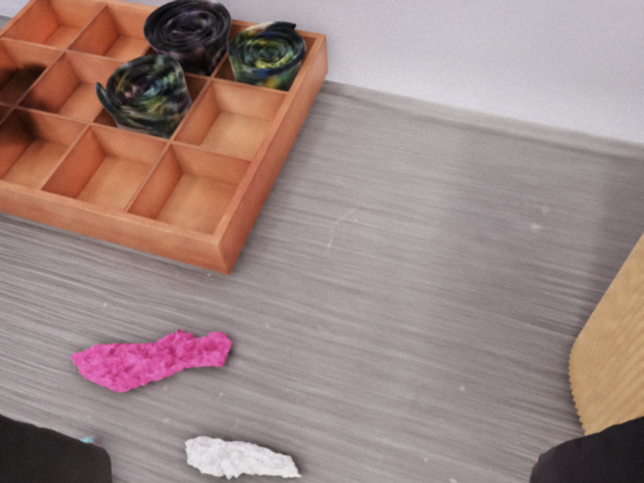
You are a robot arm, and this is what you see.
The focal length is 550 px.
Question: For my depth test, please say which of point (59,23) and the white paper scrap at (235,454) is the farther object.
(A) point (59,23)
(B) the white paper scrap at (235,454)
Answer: (A) point (59,23)

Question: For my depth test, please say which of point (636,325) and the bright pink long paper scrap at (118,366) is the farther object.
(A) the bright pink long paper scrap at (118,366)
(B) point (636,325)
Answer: (A) the bright pink long paper scrap at (118,366)

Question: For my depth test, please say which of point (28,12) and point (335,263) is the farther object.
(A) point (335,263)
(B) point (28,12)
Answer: (B) point (28,12)

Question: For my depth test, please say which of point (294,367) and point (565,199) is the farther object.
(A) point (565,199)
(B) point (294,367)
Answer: (A) point (565,199)

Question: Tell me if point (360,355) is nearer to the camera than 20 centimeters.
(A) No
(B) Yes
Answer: (A) No

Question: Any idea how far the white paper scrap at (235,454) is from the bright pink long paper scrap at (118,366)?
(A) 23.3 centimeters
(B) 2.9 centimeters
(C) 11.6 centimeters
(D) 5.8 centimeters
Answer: (C) 11.6 centimeters

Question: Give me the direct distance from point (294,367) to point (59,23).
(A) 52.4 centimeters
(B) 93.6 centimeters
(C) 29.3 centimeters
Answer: (A) 52.4 centimeters

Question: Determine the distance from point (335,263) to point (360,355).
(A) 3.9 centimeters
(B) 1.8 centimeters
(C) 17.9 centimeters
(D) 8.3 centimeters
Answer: (D) 8.3 centimeters

